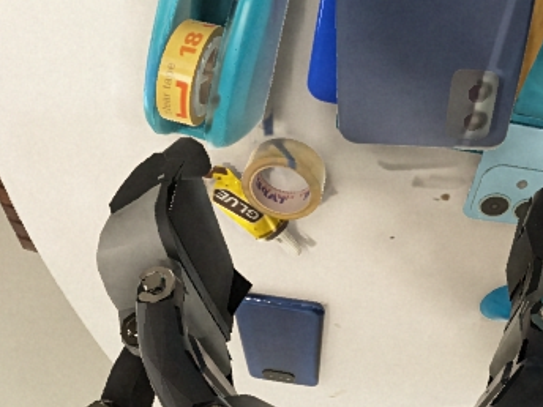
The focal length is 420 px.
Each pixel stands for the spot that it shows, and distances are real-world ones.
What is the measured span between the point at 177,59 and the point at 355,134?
83mm

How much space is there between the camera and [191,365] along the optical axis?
0.071 m

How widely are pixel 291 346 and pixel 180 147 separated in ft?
1.000

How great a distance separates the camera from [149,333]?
7.5cm

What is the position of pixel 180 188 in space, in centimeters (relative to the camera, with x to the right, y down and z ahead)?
(-2.1, -0.3, 9.8)

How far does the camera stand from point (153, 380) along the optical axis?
70 mm

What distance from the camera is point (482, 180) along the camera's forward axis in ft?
0.695

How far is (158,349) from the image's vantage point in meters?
0.073

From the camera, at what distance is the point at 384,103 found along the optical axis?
0.167m

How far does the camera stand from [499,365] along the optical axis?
87mm

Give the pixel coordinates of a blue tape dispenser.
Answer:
(217, 73)

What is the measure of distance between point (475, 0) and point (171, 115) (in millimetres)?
122

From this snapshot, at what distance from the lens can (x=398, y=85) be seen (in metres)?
0.160

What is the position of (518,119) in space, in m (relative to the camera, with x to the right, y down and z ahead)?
(0.122, -0.043, 0.183)

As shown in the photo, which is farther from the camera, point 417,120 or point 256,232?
point 256,232

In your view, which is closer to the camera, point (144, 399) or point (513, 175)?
point (144, 399)

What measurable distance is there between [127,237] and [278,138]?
15.2 cm

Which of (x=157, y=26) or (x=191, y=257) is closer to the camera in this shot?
(x=191, y=257)
